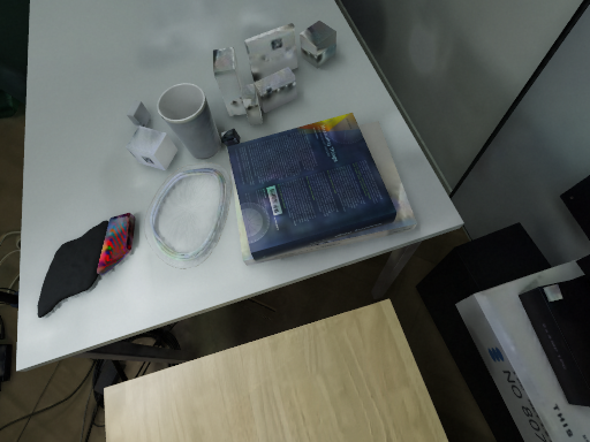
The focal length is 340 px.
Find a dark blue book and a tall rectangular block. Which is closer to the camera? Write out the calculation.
Dark blue book: at (319, 180), depth ~ 57.3 cm
Tall rectangular block: at (231, 76), depth ~ 64.7 cm
Depths: 57.3 < 64.7
Answer: dark blue book
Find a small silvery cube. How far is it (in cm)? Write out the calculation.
Pixel: (312, 47)
Edge pixels: (302, 55), (336, 31)
Size in pixels = sqrt((336 - 302)**2 + (55 - 31)**2) = 42 px
Actual size ~ 9.2 cm
Distance = focal length * actual size / size in pixels = 340 * 9.2 / 42 = 74.5 cm
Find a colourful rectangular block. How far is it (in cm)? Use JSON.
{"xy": [111, 237], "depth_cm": 62.1}
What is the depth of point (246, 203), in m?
0.568
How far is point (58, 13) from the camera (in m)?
0.952
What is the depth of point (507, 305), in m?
0.697
